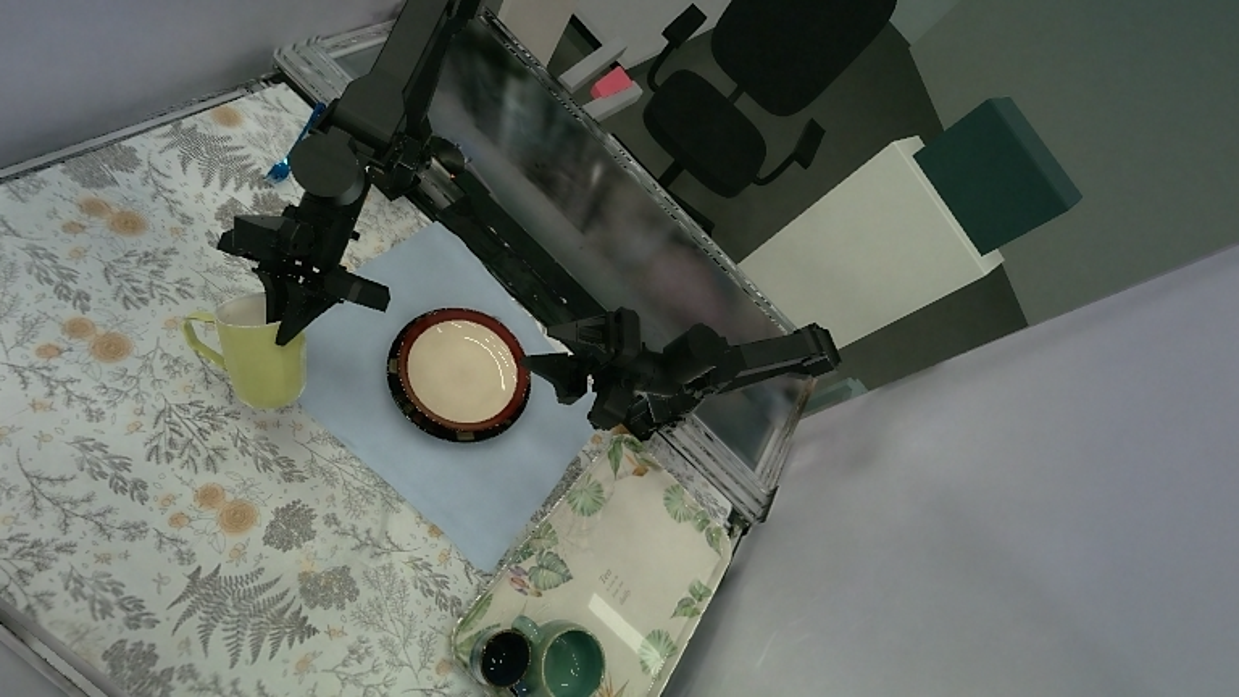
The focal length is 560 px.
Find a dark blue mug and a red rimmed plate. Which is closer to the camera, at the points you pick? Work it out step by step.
Dark blue mug: pixel (496, 667), depth: about 75.7 cm
Red rimmed plate: pixel (462, 389), depth: about 88.1 cm
Compare the depths: 75.7 < 88.1
Closer: dark blue mug
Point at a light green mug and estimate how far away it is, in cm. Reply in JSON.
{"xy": [249, 358], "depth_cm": 60.3}
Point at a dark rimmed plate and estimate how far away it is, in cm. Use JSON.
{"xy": [441, 434], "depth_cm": 83.0}
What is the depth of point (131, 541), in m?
0.64
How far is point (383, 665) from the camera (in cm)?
70.6
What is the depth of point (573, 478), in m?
0.94
